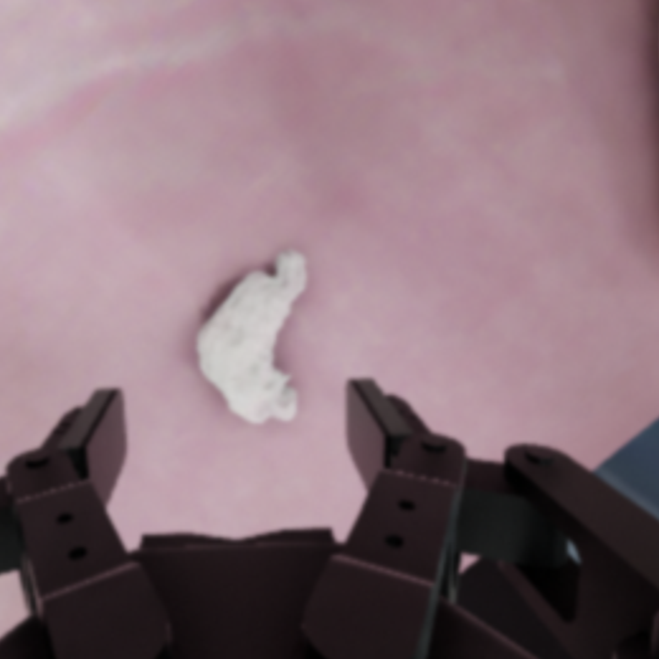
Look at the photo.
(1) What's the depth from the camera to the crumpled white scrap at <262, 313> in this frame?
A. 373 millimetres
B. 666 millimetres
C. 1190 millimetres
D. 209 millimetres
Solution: D.
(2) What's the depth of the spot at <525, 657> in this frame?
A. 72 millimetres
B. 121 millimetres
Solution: A.
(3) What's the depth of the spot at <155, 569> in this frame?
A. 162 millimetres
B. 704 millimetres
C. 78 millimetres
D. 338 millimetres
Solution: C.
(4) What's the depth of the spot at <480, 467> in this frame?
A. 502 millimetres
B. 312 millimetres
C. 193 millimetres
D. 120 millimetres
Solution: D.
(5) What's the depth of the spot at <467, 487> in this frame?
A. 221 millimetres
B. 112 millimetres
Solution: B.
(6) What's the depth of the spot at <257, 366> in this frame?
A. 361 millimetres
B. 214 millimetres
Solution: B.
